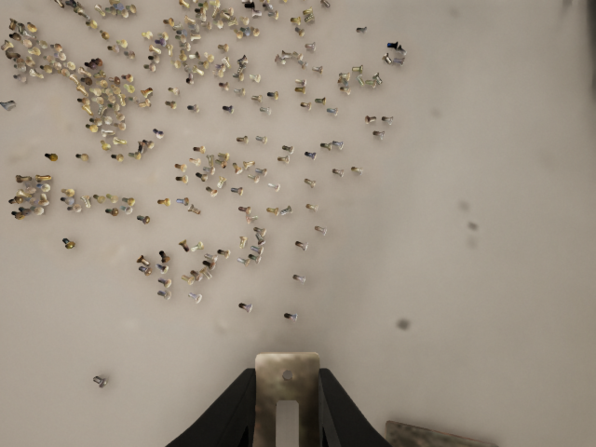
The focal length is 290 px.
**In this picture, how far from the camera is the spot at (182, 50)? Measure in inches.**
6.1 inches

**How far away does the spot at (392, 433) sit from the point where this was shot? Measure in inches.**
4.5 inches

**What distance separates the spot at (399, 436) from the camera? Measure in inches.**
4.5 inches

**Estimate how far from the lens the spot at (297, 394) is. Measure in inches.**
3.5 inches

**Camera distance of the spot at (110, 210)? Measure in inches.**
5.3 inches

